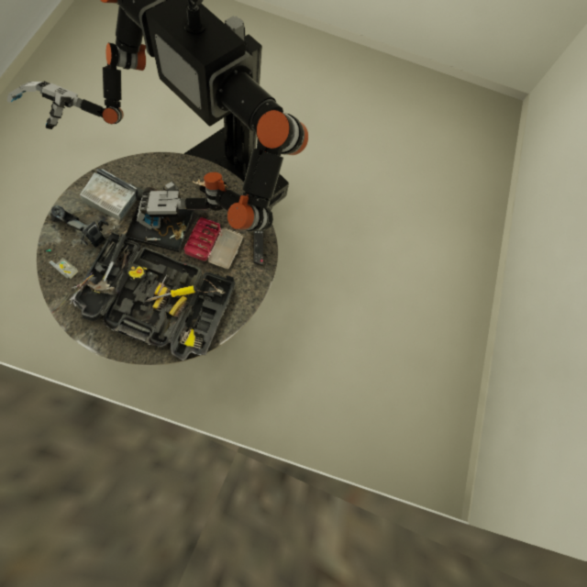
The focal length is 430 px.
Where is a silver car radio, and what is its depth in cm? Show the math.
Pixel: (122, 194)
Opposite edges: (88, 183), (131, 206)
Size in pixels = sqrt((131 - 88)^2 + (206 - 183)^2) = 49 px
Physical size: about 19.4 cm
Distance = focal length * physical size / size in pixels = 430 * 19.4 / 49 = 170.2 cm
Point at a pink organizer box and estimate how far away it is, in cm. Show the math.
Pixel: (220, 255)
Opposite edges: (190, 234), (236, 254)
Size in pixels = sqrt((236 - 190)^2 + (254 - 234)^2) = 50 px
Physical size: about 20.4 cm
Distance = focal length * physical size / size in pixels = 430 * 20.4 / 50 = 175.4 cm
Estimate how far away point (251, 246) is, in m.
1.819
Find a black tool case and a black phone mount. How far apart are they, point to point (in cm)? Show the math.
Black tool case: at (203, 317), depth: about 165.9 cm
Black phone mount: at (96, 233), depth: about 169.7 cm
Difference in the image plane: about 54.5 cm
Depth difference = 169.7 - 165.9 = 3.8 cm
Total distance = sqrt(difference in the image plane^2 + depth difference^2) = sqrt(54.5^2 + 3.8^2) = 54.6 cm
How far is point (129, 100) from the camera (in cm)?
290.4
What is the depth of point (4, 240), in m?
2.456
